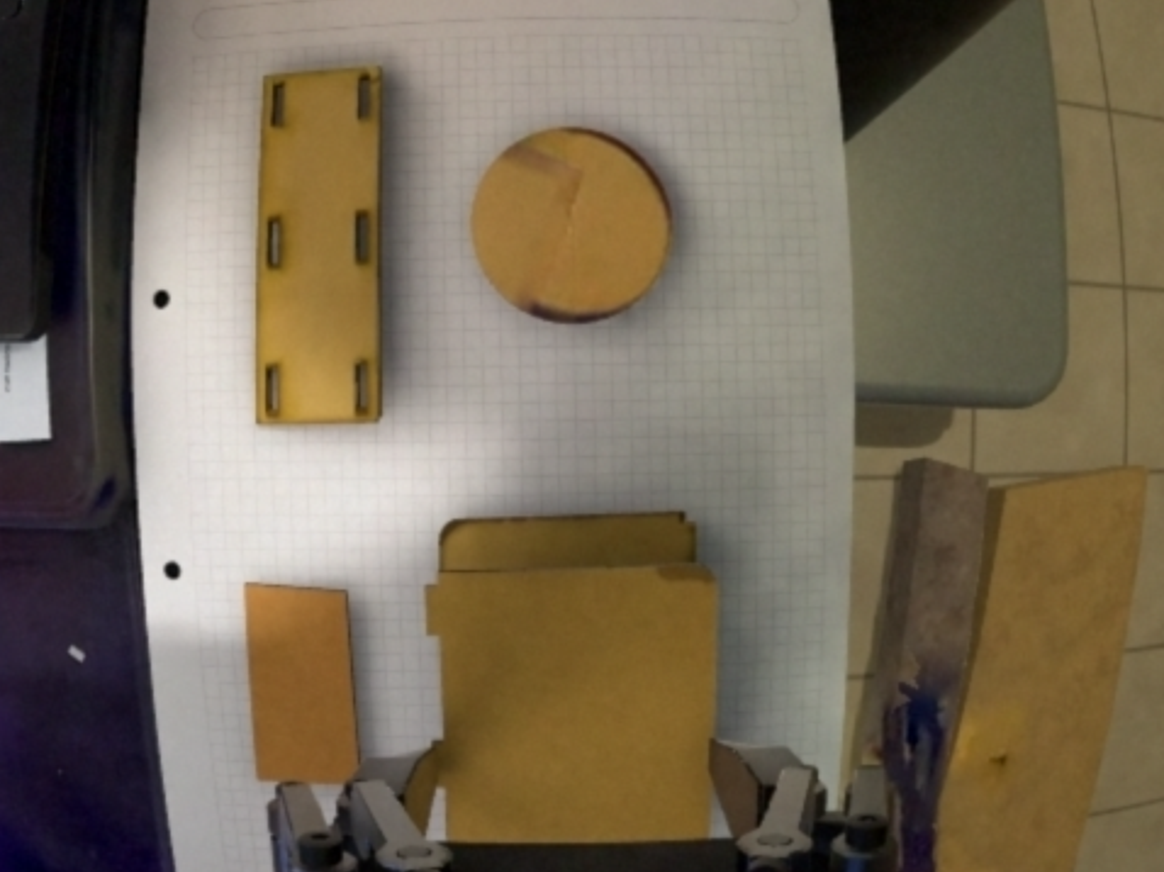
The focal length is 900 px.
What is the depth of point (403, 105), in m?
0.25
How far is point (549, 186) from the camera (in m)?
0.25
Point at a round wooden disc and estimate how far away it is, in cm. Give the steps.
Position in the image: (580, 232)
Endpoints: (469, 225), (672, 225)
Apparent size = 672 - 469 = 203 px
Real size ~ 5.6 cm
Distance from the camera = focal length * real size / apparent size = 900 * 5.6 / 203 = 24.8 cm
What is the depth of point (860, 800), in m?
0.13
